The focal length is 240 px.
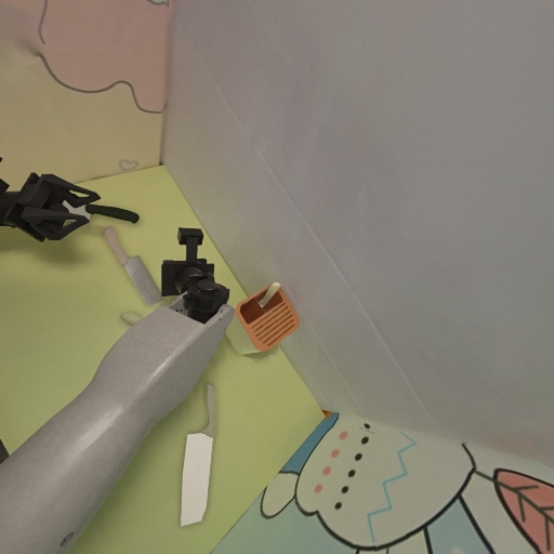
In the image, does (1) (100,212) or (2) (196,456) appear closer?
(2) (196,456)

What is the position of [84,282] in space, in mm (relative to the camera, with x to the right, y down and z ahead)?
(-512, 16, 629)

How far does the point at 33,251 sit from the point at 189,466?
0.676 metres

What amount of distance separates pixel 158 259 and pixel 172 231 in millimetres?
108

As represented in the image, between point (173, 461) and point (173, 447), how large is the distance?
0.030 m

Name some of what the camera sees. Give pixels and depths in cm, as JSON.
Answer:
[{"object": "large cleaver", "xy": [195, 480], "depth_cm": 58.1}, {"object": "pink handled cleaver knife", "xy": [154, 293], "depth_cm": 68.4}]

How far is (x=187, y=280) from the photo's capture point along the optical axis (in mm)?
415

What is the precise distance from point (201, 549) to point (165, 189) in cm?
99.1

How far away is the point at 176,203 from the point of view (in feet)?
2.644

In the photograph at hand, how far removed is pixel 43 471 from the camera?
0.215 meters

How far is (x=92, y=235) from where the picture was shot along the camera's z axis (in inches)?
26.47

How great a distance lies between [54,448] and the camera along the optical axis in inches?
8.90

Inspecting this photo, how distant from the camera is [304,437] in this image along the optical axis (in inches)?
28.73

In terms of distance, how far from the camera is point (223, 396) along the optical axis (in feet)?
2.217

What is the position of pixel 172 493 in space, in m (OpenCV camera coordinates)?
(-0.250, 0.520, 0.565)

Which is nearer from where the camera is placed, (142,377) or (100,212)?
(142,377)

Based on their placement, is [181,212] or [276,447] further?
[181,212]

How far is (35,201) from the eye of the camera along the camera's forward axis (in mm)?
393
